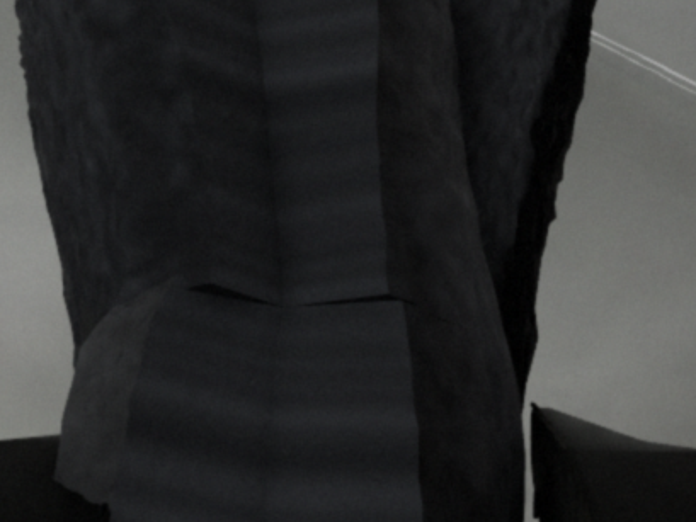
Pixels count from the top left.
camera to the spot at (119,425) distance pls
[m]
Somewhere near 0.115 m.

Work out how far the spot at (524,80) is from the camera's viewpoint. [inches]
Roughly 6.4 in from the viewpoint.

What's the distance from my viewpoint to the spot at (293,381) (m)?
Close to 0.123 m.

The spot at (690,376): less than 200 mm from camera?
no

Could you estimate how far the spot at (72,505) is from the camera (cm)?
That's 11.1 cm.

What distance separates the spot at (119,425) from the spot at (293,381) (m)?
Straight line: 0.015 m.

